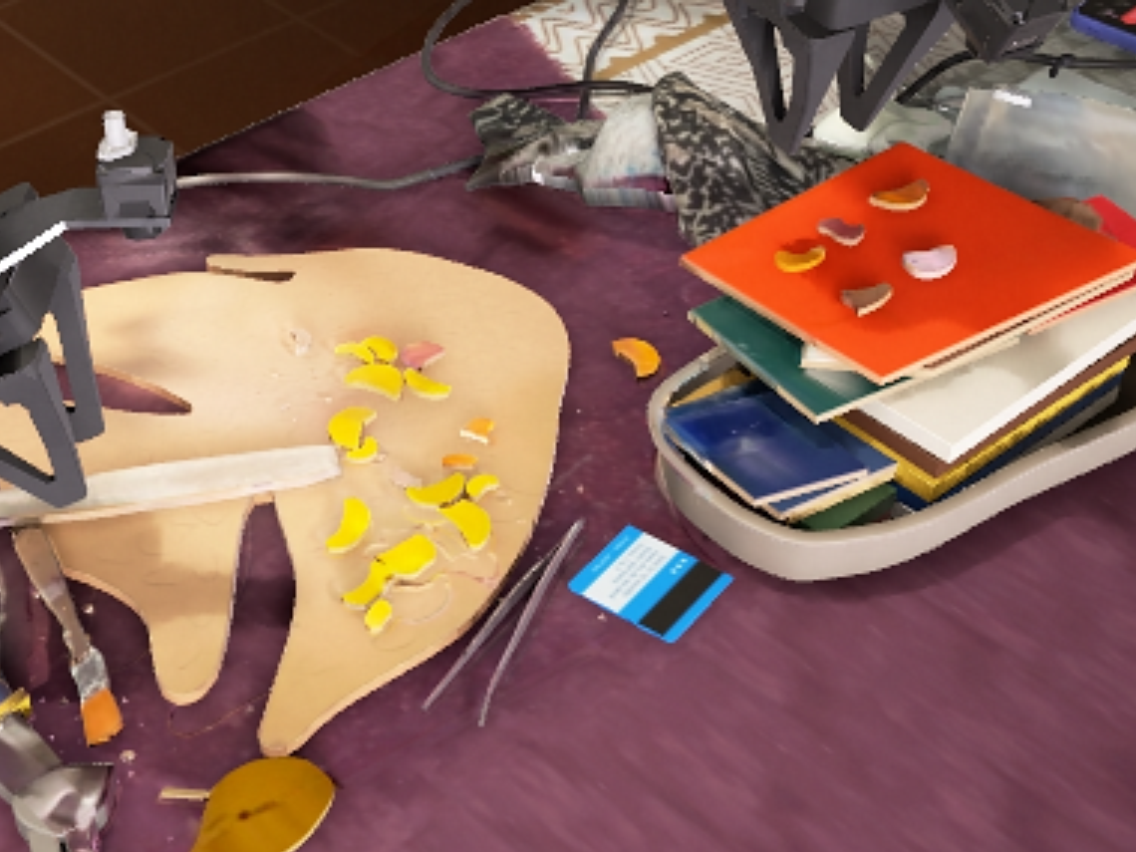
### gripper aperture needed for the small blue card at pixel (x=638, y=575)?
The small blue card at pixel (x=638, y=575) measures 53 mm across.

